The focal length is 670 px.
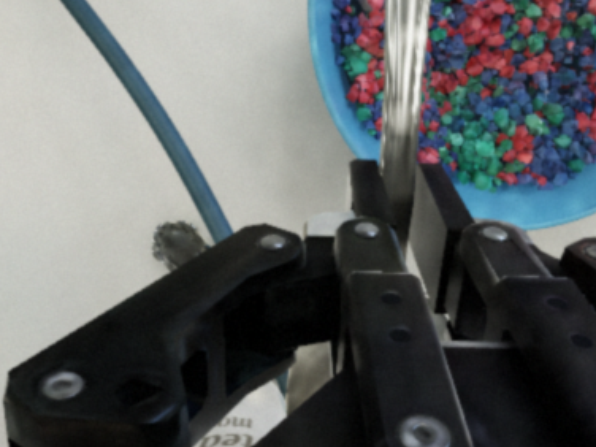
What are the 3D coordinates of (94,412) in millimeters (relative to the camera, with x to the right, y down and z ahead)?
(-25, 23, 81)

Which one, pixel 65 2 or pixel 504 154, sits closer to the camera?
pixel 65 2

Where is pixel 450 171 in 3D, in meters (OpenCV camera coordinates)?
(0.069, -0.023, 0.300)

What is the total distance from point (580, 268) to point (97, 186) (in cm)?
25.4

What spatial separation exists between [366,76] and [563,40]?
90 mm

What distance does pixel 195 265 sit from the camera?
0.369 feet

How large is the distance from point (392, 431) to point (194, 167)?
193mm

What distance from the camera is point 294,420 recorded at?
0.087m

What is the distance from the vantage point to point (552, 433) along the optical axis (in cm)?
8.5

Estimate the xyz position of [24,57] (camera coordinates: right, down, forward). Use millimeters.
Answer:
(-126, -77, 309)

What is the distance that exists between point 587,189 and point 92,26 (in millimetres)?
216

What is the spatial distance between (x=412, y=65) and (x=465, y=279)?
0.173 ft

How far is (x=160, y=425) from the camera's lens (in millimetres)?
81

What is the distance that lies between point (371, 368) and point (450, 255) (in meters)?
0.060

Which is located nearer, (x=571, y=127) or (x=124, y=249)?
(x=571, y=127)

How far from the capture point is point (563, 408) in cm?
8.4

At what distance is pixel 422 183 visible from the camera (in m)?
0.161

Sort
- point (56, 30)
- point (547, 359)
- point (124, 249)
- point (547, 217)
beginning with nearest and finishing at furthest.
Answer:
point (547, 359), point (547, 217), point (56, 30), point (124, 249)

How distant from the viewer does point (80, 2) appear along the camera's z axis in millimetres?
259

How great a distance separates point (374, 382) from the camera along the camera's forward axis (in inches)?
3.23

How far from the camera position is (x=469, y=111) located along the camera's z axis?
302mm

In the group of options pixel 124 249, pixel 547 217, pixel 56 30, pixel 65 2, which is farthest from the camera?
pixel 124 249

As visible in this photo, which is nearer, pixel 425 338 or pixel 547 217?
pixel 425 338
